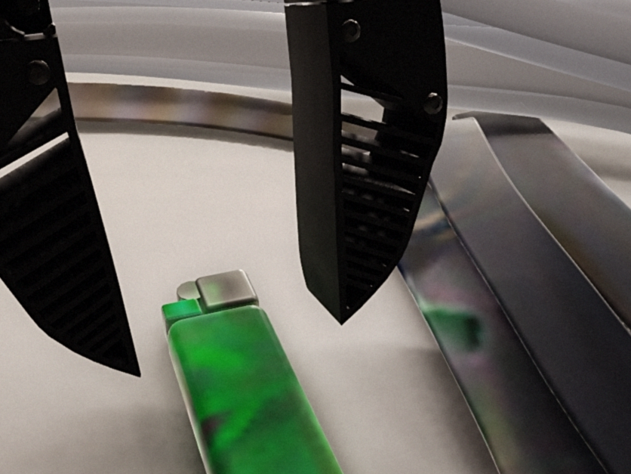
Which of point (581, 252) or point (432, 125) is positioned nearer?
point (432, 125)

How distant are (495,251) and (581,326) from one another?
1.18 inches

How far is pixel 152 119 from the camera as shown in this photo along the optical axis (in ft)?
0.849

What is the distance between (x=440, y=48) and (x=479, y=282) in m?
0.063

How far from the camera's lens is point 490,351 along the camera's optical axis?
0.553 feet

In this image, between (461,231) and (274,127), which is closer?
(461,231)

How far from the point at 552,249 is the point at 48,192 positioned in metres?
0.113

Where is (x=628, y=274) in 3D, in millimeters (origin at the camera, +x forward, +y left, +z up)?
(185, -74, -9)

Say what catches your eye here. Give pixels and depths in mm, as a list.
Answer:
- green lighter (229, 412): 150 mm

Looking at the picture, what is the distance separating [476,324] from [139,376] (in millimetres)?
76

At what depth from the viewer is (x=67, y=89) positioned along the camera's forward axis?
126mm

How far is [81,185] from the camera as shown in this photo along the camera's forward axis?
131 millimetres

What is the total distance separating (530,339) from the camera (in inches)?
6.40

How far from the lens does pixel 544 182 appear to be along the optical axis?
0.727 feet

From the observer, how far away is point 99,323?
13.8 cm

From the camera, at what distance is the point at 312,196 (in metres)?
0.162

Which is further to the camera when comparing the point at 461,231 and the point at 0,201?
the point at 461,231

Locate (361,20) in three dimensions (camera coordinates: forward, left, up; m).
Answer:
(0.141, -0.008, 0.039)
